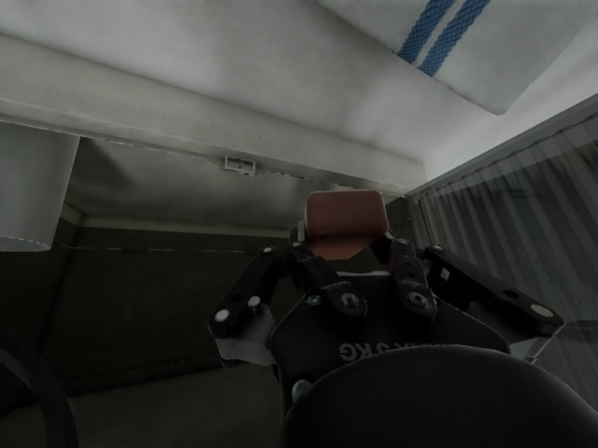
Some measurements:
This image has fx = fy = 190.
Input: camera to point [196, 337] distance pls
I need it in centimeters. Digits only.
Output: 32.5
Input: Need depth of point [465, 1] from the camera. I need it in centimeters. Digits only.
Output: 8.2
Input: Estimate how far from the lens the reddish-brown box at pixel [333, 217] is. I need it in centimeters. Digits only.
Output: 12.2
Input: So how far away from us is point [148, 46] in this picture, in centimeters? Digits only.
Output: 11.7
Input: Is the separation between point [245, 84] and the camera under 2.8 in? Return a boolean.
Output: False
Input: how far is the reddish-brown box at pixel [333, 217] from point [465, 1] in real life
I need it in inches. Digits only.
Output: 4.4
